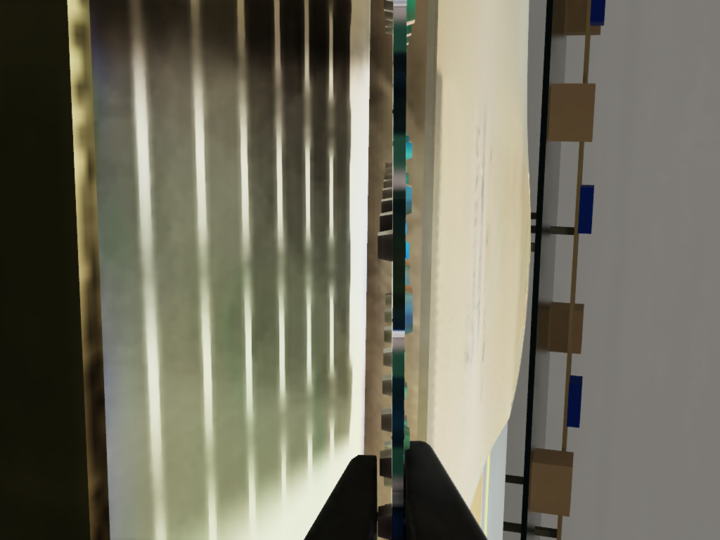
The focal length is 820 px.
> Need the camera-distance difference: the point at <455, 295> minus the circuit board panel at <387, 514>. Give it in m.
0.183 meters.
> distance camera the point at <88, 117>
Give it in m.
0.069 meters.
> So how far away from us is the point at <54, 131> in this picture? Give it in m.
0.068 meters.
